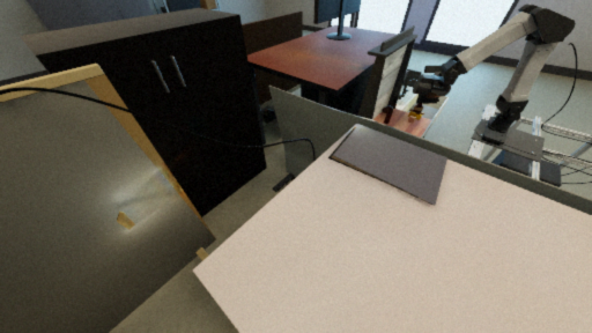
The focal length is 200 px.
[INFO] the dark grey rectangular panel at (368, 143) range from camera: 681 mm
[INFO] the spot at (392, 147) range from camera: 666 mm
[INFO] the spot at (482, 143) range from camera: 847 mm
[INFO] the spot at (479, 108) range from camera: 2181 mm
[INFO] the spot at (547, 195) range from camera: 558 mm
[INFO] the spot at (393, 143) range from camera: 679 mm
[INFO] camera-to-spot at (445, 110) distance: 2162 mm
